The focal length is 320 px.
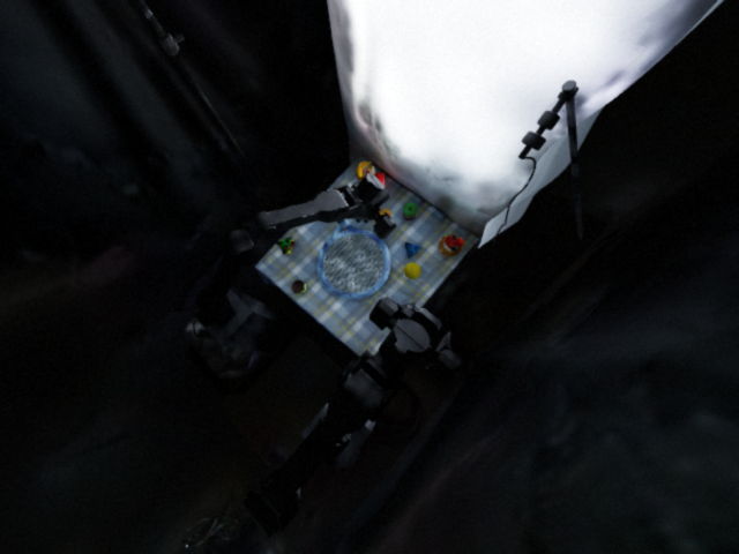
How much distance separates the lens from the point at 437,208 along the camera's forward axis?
3.372 feet

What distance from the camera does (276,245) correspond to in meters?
1.036

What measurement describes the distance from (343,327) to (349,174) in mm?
524

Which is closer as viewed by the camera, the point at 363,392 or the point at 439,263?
the point at 363,392

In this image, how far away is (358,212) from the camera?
84.6 cm

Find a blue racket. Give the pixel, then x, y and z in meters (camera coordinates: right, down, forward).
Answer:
(344, 293), at (-0.075, 0.051, 0.955)

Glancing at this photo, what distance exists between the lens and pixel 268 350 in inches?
51.55

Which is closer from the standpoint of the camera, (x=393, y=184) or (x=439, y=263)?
(x=439, y=263)

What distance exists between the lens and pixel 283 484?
0.448 meters

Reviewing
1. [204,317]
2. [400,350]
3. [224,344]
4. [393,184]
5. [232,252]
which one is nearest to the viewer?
[400,350]

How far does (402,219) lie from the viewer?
1026 mm

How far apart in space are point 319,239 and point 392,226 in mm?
263

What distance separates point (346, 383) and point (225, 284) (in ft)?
1.638

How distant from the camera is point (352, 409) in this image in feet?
1.487

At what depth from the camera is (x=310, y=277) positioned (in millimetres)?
995

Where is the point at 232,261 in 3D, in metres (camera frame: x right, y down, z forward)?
(-0.316, -0.036, 0.714)

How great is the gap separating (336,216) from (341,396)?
1.498 ft

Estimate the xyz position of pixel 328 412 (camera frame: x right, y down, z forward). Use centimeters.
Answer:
(-6.0, 19.9, 46.1)
